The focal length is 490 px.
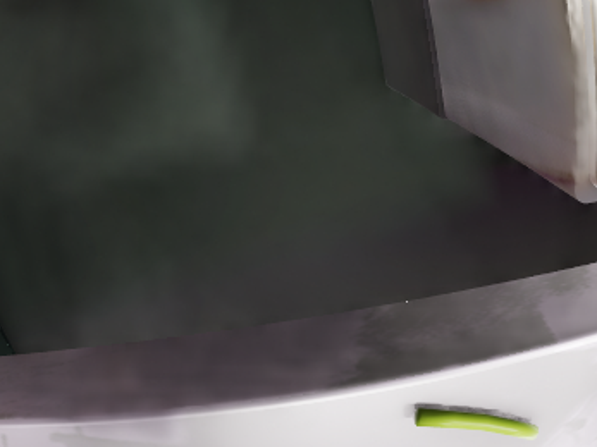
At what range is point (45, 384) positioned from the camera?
0.159 metres

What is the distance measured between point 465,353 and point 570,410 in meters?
0.057

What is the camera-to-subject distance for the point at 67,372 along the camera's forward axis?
165mm

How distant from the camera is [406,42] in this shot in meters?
0.682

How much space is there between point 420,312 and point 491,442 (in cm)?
5.6

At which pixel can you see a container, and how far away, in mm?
[410,26], 642 mm

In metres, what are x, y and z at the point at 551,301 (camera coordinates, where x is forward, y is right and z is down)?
(0.161, 0.092, 0.027)

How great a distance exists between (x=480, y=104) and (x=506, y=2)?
0.444 ft

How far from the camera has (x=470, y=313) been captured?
0.164 m

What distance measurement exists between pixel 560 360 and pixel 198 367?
122mm

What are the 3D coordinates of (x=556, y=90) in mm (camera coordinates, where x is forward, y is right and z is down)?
(324, 192, -100)

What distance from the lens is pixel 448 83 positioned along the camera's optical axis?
22.21 inches

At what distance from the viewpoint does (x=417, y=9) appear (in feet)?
1.932

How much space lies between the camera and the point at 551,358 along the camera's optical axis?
143 millimetres

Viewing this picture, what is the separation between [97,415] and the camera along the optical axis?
14.3cm
